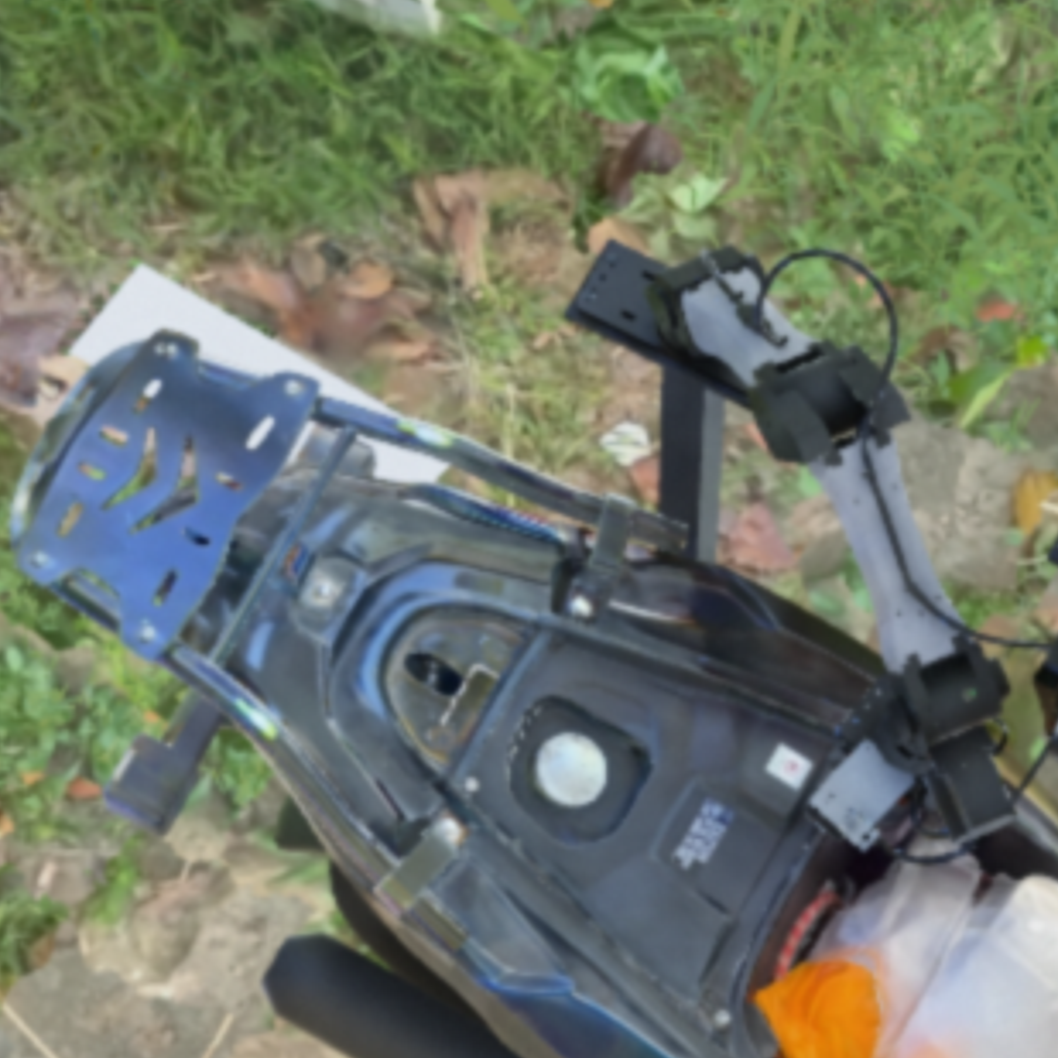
The estimated width of the black plastic panel @ 689,898 is 0.3 m.
Along the camera's viewing axis, the orange bag @ 802,1008 is 4.5 m out.
As far as I can tell, the black plastic panel @ 689,898 is 4.4 m from the camera.
